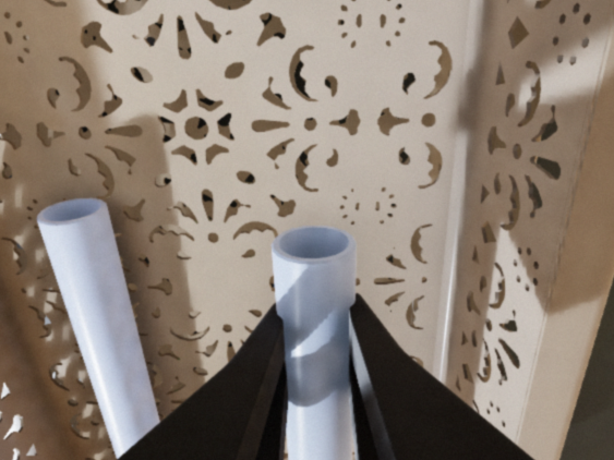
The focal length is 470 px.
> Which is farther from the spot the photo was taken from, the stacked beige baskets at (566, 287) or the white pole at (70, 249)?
white pole
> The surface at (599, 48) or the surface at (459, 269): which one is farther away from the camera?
surface at (459, 269)
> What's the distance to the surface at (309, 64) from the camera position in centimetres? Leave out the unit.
12.5
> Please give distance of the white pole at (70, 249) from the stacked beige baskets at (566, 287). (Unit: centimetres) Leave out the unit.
12.6
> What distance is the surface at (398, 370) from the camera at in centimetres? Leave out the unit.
7.5
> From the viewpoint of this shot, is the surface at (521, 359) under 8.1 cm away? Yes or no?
no
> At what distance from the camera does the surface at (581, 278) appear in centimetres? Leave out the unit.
9.9
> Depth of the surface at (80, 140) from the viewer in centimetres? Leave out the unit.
13.5
